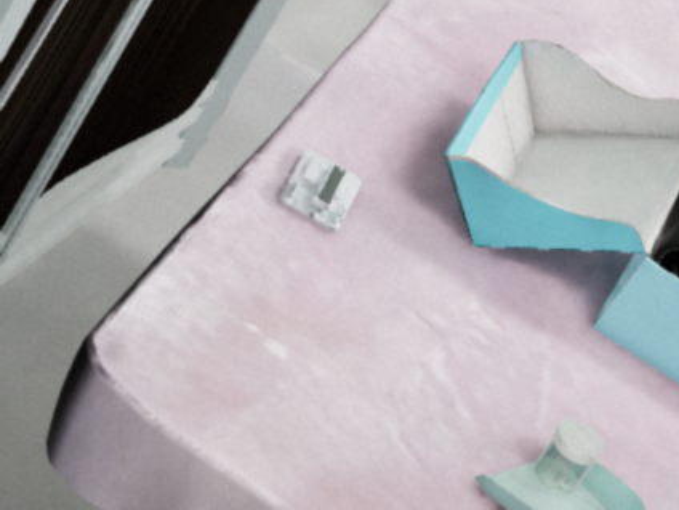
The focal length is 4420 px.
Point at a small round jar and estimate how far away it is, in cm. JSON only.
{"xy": [562, 477], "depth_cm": 413.5}
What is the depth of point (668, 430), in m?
4.336
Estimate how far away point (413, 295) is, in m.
4.294
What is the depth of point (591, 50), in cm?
485.5
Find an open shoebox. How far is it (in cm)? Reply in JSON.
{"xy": [518, 165], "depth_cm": 457.9}
